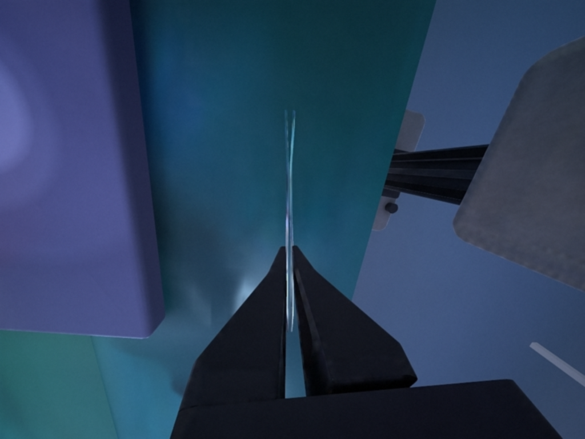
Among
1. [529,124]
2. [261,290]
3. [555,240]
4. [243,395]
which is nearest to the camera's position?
[243,395]

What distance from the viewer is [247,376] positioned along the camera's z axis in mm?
36

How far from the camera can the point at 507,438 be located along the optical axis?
0.100ft

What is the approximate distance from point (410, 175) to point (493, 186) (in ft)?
1.029

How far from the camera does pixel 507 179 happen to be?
14.5 centimetres

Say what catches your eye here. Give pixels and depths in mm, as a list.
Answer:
- silver tweezers (292, 234): 107 mm

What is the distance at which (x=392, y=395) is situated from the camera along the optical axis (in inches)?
1.36

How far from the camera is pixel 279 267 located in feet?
0.268

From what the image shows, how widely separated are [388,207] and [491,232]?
587mm

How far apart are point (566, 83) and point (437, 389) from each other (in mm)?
223

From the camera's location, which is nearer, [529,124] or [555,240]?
[555,240]

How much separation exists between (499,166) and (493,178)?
1.1cm

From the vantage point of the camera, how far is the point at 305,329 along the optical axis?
3.45 inches

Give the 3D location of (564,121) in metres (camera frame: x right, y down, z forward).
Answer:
(0.185, -0.067, 0.120)

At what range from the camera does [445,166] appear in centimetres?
34.6

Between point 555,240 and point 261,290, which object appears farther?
point 555,240

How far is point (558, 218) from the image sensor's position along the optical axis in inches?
4.54

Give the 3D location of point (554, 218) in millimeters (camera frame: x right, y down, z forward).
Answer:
(173, -1, 117)
